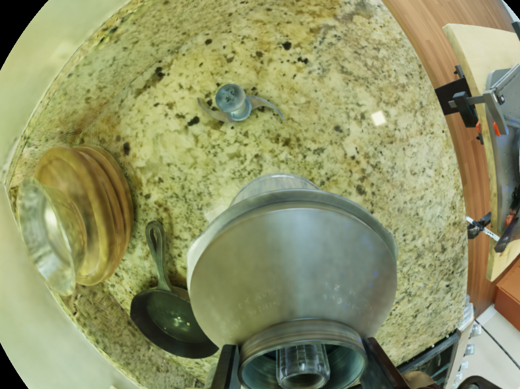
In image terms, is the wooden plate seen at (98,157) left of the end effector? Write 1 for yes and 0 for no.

1

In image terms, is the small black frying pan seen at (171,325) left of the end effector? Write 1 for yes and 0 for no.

1

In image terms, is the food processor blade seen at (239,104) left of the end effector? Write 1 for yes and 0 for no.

1

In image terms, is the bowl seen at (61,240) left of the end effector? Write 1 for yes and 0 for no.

1

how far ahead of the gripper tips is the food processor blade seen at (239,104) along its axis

9.4 centimetres.

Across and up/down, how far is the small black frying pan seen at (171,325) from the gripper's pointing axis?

19.3 centimetres left; 14.7 centimetres down.

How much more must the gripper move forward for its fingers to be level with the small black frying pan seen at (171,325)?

20.9 centimetres.

